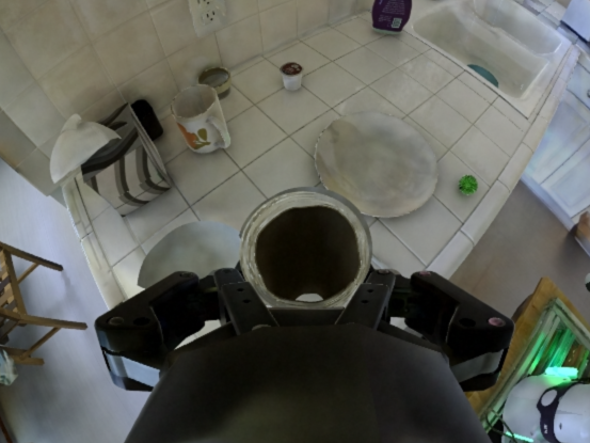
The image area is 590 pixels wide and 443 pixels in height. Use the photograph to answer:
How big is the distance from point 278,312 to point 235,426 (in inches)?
2.98

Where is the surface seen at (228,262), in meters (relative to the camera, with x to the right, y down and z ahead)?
(-0.046, 0.028, 0.208)

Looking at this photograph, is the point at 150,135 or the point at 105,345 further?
the point at 150,135

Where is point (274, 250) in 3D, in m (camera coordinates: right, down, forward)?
(-0.012, 0.017, 0.178)

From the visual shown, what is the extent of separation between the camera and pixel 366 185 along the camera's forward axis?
19.72 inches

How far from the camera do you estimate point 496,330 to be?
77 millimetres

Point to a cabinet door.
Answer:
[578,180]

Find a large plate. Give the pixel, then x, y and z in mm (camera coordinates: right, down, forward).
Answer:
[359,163], at (112, -100, 518)

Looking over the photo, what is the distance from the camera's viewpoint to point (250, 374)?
0.038 m

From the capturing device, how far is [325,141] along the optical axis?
518 mm

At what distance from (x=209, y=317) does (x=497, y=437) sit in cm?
65.6

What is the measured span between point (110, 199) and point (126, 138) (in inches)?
4.22

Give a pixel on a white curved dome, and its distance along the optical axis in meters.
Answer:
(73, 146), 0.365 meters

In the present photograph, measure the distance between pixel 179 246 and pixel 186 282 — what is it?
4.1cm

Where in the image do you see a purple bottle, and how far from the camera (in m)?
(389, 11), 0.616 m

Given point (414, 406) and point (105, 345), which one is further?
point (105, 345)

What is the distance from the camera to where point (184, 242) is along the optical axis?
0.159 meters

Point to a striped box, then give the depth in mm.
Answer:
[138,180], 443 mm

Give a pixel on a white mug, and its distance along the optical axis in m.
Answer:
(197,133), 0.484 m

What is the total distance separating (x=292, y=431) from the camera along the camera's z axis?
0.090 ft

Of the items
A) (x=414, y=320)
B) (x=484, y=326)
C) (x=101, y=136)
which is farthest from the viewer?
(x=101, y=136)

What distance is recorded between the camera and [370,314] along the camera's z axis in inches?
3.52

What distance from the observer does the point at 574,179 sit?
119.2 centimetres
